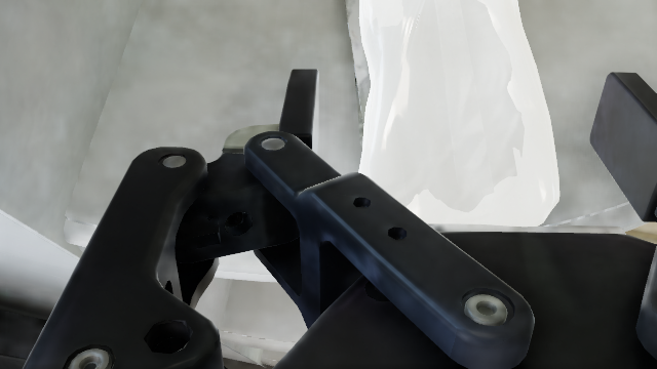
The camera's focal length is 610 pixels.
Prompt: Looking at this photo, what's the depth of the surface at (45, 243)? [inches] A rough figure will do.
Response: ~7 in.

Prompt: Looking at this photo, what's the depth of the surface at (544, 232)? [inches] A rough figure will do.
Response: ~4 in.

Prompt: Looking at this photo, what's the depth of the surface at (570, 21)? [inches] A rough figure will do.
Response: ~8 in.

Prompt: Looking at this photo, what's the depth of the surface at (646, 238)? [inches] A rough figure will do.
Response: ~32 in.

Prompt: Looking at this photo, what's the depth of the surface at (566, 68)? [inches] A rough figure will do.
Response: ~7 in.

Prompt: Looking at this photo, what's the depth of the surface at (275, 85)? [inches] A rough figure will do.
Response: ~7 in.

